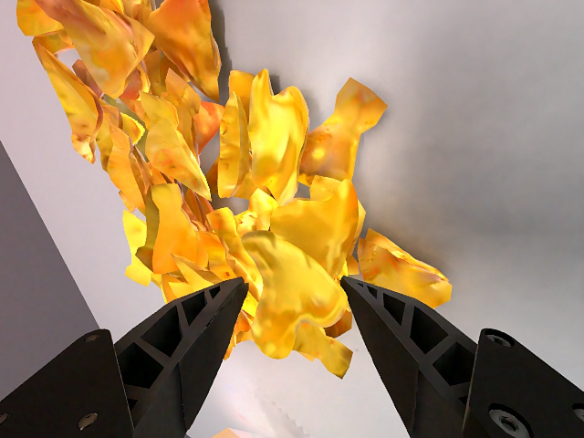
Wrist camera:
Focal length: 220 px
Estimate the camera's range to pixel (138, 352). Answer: 64 millimeters or so.
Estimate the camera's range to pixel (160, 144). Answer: 165 millimeters or so.
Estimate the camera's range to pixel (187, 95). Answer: 142 millimeters or so.
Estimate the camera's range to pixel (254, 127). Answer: 146 millimeters or so.
